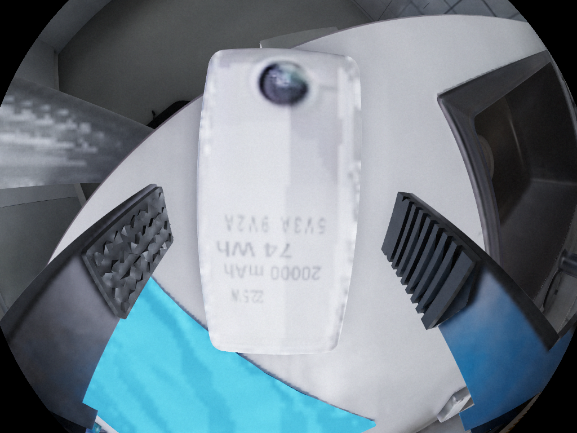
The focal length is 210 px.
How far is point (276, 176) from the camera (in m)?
0.079
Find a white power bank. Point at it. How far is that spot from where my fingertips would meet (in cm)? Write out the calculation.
Where the fingertips would meet: at (281, 219), depth ≈ 6.9 cm
White power bank: at (291, 265), depth ≈ 8.5 cm
Forward = object depth - fingertip depth = 8.5 - 6.9 = 1.6 cm
Right of the fingertips ≈ 0.3 cm
Down from the fingertips ≈ 1.9 cm
Distance = √(forward² + right² + down²) = √(1.6² + 0.3² + 1.9²) = 2.5 cm
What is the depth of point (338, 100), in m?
0.075
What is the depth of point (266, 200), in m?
0.080
